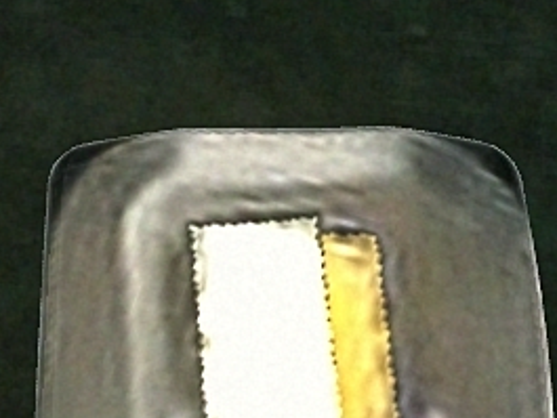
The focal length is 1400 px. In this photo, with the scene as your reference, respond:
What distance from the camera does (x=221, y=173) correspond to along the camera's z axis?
13.9 centimetres

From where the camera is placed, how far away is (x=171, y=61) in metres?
0.18

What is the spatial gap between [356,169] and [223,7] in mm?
53

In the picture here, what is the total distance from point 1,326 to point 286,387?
4.8 centimetres

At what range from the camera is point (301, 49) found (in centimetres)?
18.3

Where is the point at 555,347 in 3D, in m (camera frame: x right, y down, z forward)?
(0.033, 0.016, 0.166)

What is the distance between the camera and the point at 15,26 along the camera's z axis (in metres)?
0.18

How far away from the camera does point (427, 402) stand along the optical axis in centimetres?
13.0

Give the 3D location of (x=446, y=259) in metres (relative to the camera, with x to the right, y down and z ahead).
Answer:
(0.016, 0.005, 0.137)

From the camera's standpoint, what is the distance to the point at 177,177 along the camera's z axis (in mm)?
139

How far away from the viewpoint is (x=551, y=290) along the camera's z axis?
170mm

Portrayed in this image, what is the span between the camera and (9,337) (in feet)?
0.54

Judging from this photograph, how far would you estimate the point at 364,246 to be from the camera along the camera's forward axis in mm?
136

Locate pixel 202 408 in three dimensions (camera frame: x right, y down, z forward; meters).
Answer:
(-0.007, 0.018, 0.128)
